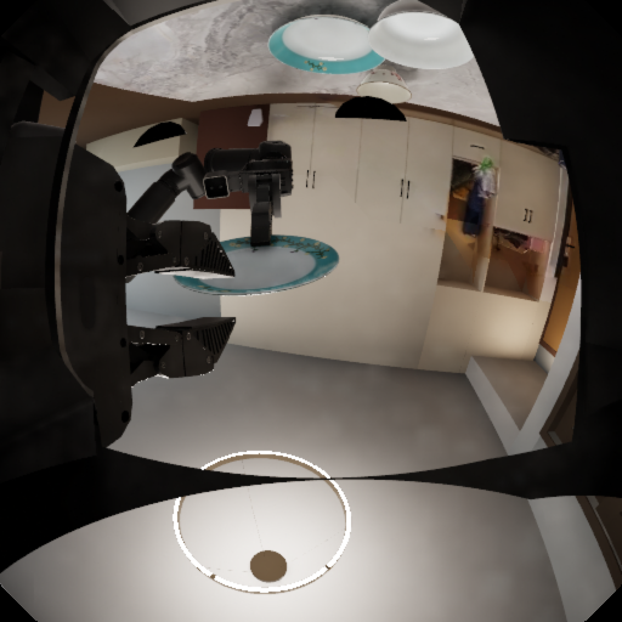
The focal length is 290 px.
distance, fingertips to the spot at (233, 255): 162 millimeters
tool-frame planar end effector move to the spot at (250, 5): left 26 millimeters, up 440 millimeters
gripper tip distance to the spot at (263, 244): 187 millimeters
